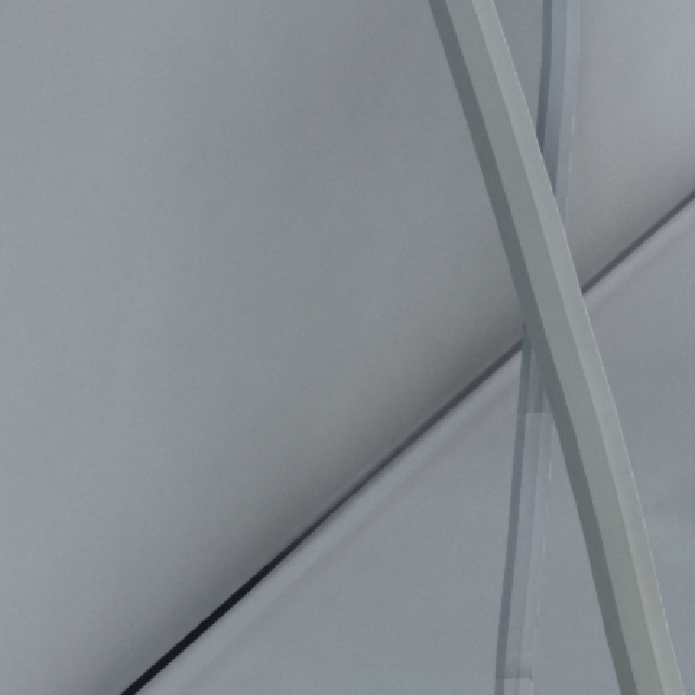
Input: Camera distance of point (620, 600)? No need to be exact.
Output: 16 in.
Input: What's the depth of point (614, 610) in this frame? No need to be exact.
Output: 16 in.
Input: Work out how far point (620, 517) is from the camera's viewpoint. No need to be exact.
Output: 16 in.
Input: Estimate the distance from the camera to point (552, 133). No need to be exact.
Output: 17 in.
Input: dist point (620, 600) to point (549, 145)? No need to be exact.
Output: 3 in.
Input: How far does point (478, 41) lie from the point of view of this shot? No need to be exact.
Output: 16 in.
Input: what is distance of point (570, 451) to the camera
No need to be exact.
Output: 16 in.
Input: I need the actual distance from point (552, 133) to point (614, 610), not the on-screen one. No need to be exact.
Output: 3 in.
